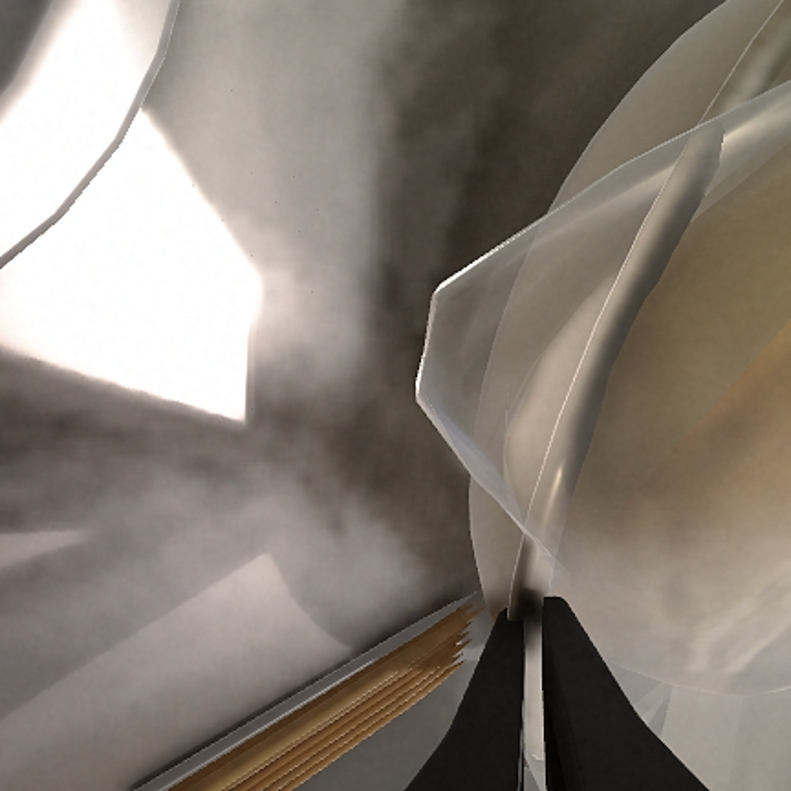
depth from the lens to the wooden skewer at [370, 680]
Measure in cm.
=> The depth is 14.4 cm.
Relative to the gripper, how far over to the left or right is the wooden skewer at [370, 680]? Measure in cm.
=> Looks like 3.1 cm left.
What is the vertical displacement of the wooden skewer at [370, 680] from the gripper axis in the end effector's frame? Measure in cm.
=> It's 3.4 cm down.
